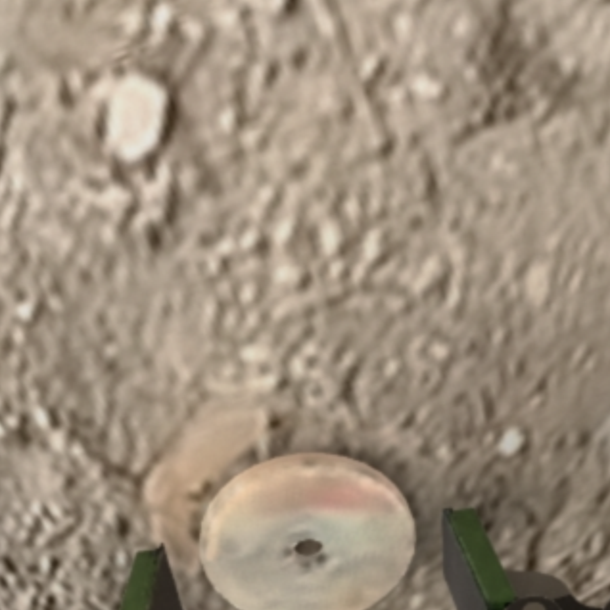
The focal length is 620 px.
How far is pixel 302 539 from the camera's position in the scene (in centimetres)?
15.1

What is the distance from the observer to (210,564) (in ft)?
0.498

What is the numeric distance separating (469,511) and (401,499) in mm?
18

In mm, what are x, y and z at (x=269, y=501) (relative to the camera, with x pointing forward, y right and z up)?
(147, -9, -48)

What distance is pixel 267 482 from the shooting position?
0.146m

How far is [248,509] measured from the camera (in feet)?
0.484

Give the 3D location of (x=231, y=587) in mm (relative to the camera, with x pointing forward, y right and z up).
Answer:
(155, -20, -76)

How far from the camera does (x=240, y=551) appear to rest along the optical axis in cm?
15.1

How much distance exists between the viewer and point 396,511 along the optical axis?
15.1 cm

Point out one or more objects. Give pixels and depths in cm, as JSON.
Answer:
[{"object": "round beige disc", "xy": [376, 522], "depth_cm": 15.1}]

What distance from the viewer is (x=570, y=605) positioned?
0.107 meters

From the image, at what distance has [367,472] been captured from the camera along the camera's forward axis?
0.147 meters
